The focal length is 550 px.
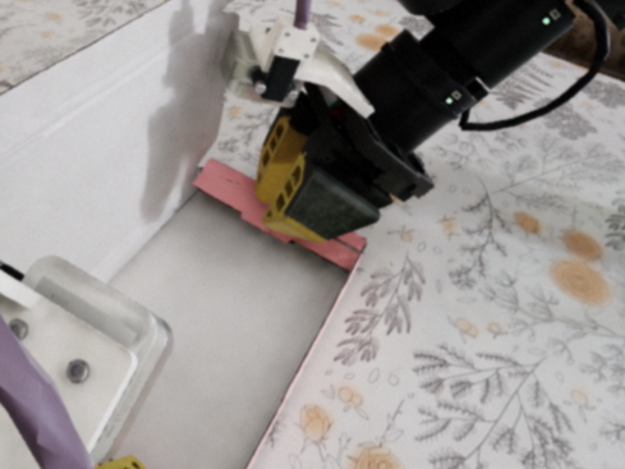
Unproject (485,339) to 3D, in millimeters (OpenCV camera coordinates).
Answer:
(103, 61, 401)

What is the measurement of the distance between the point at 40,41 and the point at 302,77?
0.37 meters

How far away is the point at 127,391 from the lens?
0.455ft

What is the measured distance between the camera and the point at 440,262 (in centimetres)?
43.6

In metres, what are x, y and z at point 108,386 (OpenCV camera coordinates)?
(-0.049, 0.035, 0.132)

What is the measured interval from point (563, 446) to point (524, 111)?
1.132 feet

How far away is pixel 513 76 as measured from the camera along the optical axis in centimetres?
65.0

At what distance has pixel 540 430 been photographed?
37.0cm

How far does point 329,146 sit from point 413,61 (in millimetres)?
63

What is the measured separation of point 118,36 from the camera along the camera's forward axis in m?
0.22

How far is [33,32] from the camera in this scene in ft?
1.68

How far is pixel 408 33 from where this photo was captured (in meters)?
0.31

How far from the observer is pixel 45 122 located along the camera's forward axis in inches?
8.08

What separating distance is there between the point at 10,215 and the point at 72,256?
0.07m

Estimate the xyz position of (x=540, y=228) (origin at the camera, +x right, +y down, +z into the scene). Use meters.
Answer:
(0.170, -0.012, 0.487)

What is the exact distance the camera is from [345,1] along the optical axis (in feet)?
2.30

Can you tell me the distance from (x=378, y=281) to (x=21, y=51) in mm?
398
